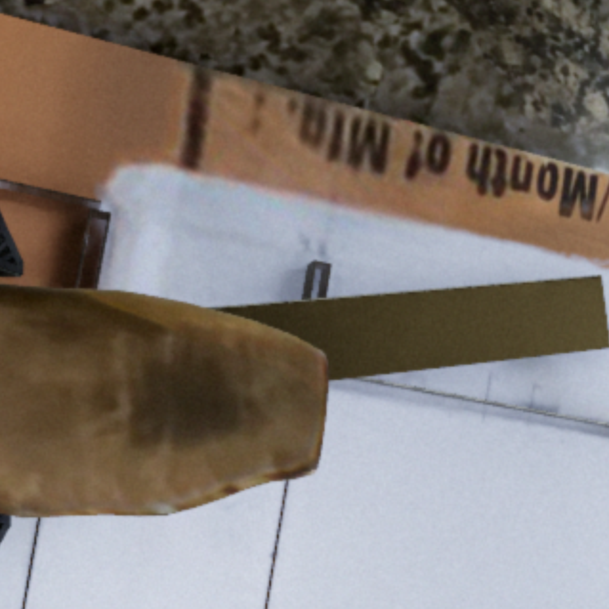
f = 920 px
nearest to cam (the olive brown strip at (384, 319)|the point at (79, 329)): The point at (79, 329).
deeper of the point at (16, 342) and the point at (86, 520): The point at (86, 520).
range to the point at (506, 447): 28.5 centimetres.
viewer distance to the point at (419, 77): 30.7 centimetres.
